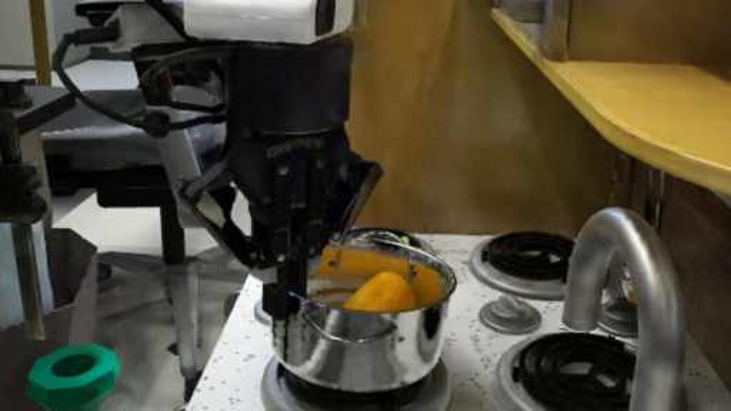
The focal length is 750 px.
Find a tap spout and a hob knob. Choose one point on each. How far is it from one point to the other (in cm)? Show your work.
Tap spout: pixel (634, 250), depth ≈ 32.4 cm
Hob knob: pixel (506, 306), depth ≈ 63.7 cm
Difference across the image ≈ 10.0 cm
Depth difference = 63.7 - 32.4 = 31.3 cm
Total distance = √(difference across the image² + depth difference²) = √(10.0² + 31.3²) = 32.9 cm
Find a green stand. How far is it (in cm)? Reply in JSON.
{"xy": [70, 367], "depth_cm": 120.8}
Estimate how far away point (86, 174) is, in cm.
143.7
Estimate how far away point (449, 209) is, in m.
0.81
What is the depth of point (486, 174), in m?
0.80
